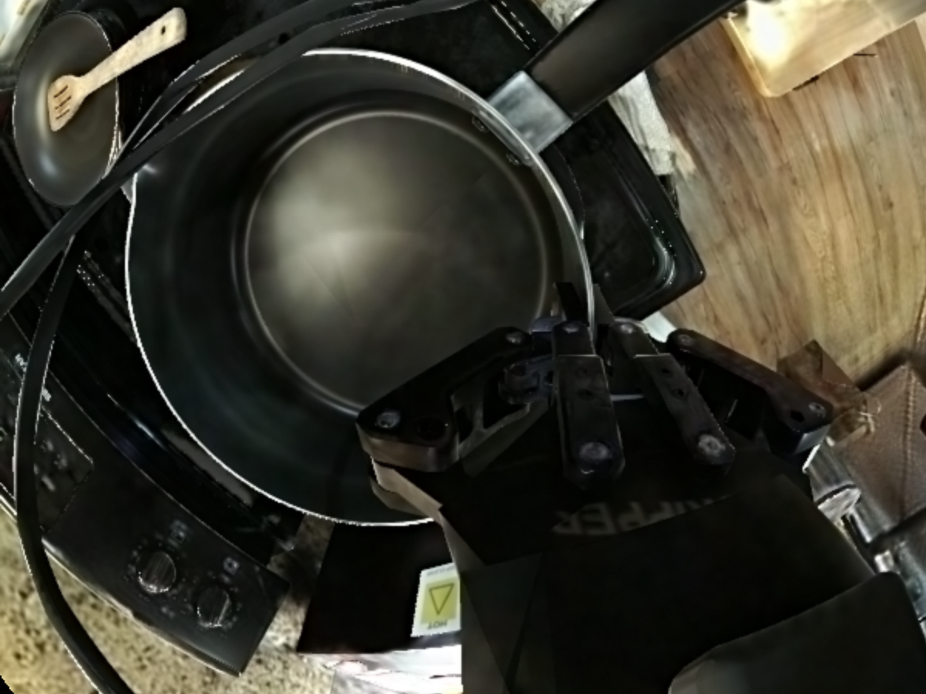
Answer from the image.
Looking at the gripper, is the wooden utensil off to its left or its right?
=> left
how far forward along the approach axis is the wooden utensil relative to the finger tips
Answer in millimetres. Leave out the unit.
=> 98
